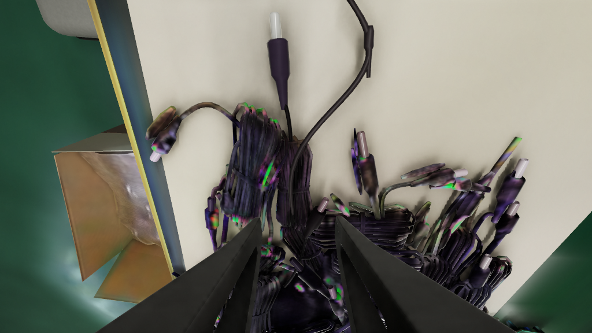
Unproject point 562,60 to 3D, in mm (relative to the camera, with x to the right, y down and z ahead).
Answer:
(156, -62, 125)

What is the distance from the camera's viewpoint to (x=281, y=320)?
0.202 m

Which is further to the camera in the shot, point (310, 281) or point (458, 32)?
point (310, 281)

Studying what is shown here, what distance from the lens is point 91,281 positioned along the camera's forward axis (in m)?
1.373

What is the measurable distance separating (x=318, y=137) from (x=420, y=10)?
0.287ft

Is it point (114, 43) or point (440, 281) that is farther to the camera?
point (440, 281)

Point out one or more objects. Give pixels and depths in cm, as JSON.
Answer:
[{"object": "black cord", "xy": [289, 211], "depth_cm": 16.1}, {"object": "brown cardboard box", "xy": [80, 192], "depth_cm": 66.0}]

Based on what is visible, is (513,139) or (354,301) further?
(513,139)

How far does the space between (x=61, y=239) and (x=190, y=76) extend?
5.636 feet

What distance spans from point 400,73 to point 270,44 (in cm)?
7.9

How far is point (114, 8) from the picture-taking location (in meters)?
0.113

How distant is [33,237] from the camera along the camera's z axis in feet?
3.912

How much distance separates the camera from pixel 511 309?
0.864 feet

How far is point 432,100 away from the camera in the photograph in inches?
5.31

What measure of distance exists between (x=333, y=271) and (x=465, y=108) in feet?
0.522

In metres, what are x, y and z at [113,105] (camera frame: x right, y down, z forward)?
(-0.736, -0.246, 0.859)

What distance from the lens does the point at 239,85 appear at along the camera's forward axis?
130mm

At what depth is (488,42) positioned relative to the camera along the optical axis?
0.120 m
